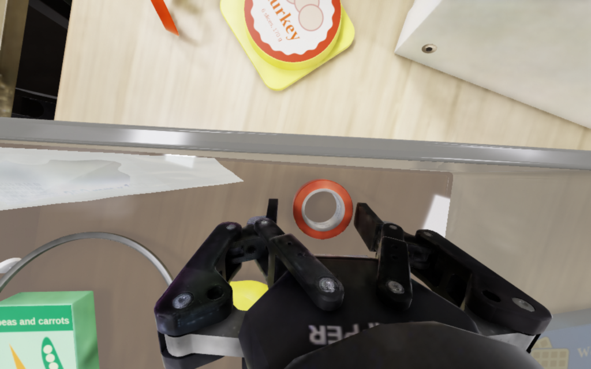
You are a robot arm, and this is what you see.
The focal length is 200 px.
camera depth of point column 89, row 2 (inches): 6.8
farther of the flat whitish sheet at column 32, row 168 and point column 165, row 42: point column 165, row 42
point column 165, row 298 camera depth (inches): 2.6
closest between point column 47, row 168 and point column 13, row 65: point column 47, row 168
point column 56, row 73 camera depth (inches): 30.3
